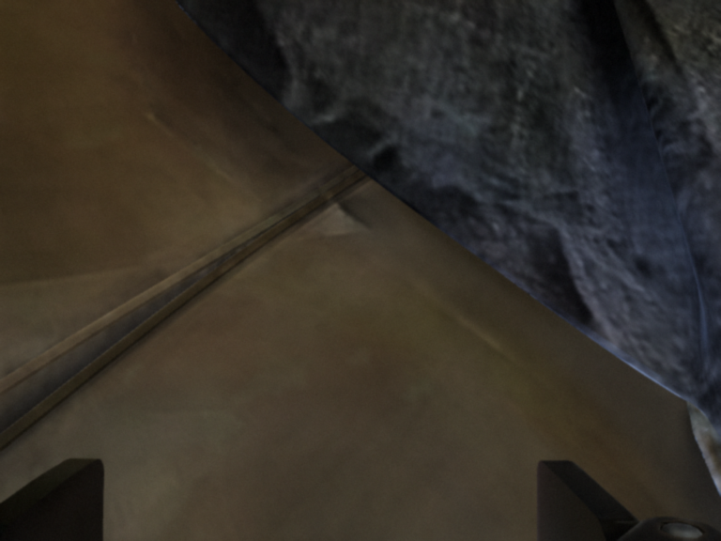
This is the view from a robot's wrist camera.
Input: dist the point at (86, 438) to the point at (519, 215)? Answer in centimetres.
Output: 21.7
Input: Estimate the camera's range to the point at (228, 201). Answer in centimetres.
Output: 36.0
Input: Guess how far the point at (86, 438) is from the lens. Answer in centimetres.
Output: 26.2
Input: Please report the distance between the lens and the point at (100, 12). Answer in centimetres.
Output: 37.4
Input: Does the gap between the lens and the point at (519, 215) exceed 16 centimeters?
Output: Yes
Input: How far is the point at (668, 7) from the point at (228, 201)? Answer in centimetres.
Output: 23.1
Input: How far into the scene is the point at (138, 363), counting from the camera? Answer in centimetres.
Output: 28.9
